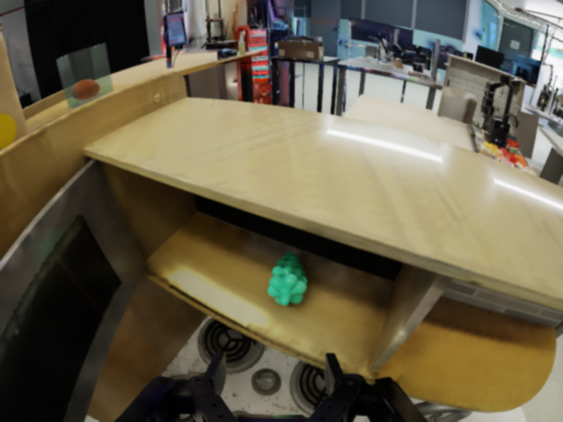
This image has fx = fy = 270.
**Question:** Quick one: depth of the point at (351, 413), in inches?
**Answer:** About 4.6 in

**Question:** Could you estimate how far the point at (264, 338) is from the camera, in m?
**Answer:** About 0.254 m

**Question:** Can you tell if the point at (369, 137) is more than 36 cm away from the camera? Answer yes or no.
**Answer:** No

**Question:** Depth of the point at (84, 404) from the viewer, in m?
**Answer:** About 0.166 m

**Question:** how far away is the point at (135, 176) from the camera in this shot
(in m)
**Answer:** About 0.282 m

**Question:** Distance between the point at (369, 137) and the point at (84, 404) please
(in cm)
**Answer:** About 36.5 cm

